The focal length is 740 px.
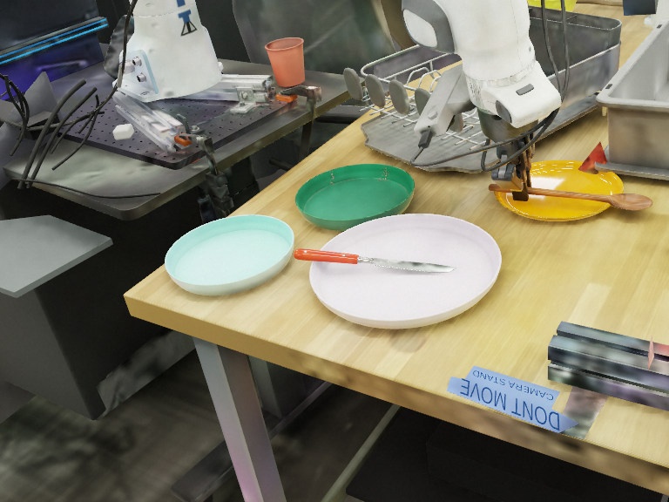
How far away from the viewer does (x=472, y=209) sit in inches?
42.29

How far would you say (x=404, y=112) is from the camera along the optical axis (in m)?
1.19

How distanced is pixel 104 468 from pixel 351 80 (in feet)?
3.60

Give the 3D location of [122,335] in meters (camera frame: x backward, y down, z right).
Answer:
(-1.871, 0.215, -0.537)

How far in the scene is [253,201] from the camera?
120.2 centimetres

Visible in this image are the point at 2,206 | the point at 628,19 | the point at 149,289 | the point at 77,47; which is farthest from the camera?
the point at 77,47

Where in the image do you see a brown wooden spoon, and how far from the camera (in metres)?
(616, 199), 0.996 metres

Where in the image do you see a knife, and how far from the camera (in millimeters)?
(309, 254), 972 millimeters

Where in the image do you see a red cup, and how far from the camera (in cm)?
(283,55), 146.2 cm

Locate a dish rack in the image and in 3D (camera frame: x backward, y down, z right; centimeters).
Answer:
(401, 134), at (-129.2, -20.3, 11.6)

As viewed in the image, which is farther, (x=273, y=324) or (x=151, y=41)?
(x=151, y=41)

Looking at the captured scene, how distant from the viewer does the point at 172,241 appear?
77.19 inches

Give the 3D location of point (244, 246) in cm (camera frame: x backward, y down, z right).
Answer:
(-107.9, -0.7, -13.2)

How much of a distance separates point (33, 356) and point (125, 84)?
0.81m

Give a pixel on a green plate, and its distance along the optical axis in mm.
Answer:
(324, 193), 1182 mm

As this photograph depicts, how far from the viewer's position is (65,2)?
177.1cm

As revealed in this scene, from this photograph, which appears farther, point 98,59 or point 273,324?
point 98,59

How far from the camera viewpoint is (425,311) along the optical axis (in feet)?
2.89

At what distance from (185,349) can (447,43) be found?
53.44 inches

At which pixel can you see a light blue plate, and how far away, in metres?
(242, 240), 1.095 metres

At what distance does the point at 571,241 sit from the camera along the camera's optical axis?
96.5 cm

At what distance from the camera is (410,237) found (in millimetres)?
1028

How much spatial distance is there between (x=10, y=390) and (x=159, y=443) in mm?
550
